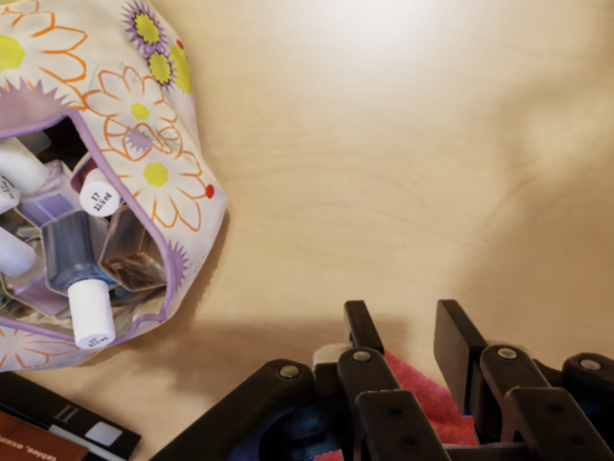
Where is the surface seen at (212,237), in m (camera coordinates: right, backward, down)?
(-0.049, -0.261, 0.004)

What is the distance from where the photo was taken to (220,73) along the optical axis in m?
0.302

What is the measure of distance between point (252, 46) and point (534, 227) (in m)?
0.205

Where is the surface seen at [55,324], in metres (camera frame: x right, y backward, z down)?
(-0.156, -0.314, 0.058)

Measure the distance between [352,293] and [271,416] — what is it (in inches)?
8.69

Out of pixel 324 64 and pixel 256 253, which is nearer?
pixel 324 64

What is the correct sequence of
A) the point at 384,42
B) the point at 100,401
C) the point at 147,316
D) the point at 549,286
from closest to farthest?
1. the point at 147,316
2. the point at 384,42
3. the point at 549,286
4. the point at 100,401

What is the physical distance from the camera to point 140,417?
1.117 feet

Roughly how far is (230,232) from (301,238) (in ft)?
0.147

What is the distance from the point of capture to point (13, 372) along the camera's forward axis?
1.093ft

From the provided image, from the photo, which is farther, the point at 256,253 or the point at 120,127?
the point at 256,253

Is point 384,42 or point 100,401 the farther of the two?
point 100,401

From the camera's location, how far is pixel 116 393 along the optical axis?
0.338m

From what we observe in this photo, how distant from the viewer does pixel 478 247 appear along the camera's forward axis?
1.033 feet

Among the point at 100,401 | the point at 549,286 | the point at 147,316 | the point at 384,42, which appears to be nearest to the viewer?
the point at 147,316

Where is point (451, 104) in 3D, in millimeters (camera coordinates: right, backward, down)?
(87, -301, -76)

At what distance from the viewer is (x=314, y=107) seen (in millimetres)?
304

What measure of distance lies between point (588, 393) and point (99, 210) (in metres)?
0.202

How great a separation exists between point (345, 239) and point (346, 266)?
18 mm

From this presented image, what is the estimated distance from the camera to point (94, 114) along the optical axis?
22.8 centimetres

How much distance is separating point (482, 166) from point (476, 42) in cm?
7.2

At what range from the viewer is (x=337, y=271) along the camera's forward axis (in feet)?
1.050

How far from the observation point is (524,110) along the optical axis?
0.985 ft
